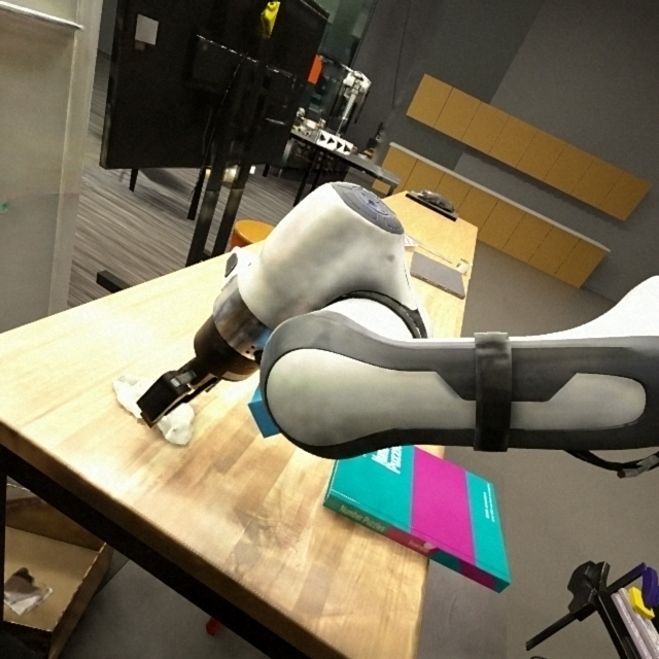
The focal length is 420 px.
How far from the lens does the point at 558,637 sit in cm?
162.3

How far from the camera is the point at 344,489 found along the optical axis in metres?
0.504

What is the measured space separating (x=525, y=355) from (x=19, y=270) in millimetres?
1629

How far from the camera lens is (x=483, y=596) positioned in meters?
1.639

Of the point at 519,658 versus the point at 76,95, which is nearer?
the point at 76,95

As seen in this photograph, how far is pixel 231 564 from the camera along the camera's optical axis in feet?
1.326

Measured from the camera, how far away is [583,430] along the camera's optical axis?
21.8cm

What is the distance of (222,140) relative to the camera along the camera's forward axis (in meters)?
2.052

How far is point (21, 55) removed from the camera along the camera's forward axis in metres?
1.065

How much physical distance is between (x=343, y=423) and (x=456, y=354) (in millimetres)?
79

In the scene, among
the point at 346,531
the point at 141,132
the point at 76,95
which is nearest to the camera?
the point at 346,531

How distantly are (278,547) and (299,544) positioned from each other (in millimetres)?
24

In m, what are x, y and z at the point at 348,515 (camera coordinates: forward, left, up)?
(0.498, -0.023, -0.221)

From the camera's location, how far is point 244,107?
2094mm

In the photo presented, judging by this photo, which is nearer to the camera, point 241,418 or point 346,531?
point 346,531

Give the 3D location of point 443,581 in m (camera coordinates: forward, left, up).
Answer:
(1.624, -0.441, -0.975)

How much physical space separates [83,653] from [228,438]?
38.06 inches

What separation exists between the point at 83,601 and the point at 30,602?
0.152 meters

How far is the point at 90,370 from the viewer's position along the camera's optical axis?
0.530 m

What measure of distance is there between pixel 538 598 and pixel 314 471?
1755 mm

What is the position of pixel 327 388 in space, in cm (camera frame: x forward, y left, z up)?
(25.1, 0.1, -3.5)

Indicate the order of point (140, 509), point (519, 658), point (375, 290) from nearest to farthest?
point (375, 290) < point (140, 509) < point (519, 658)

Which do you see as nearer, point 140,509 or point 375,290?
point 375,290
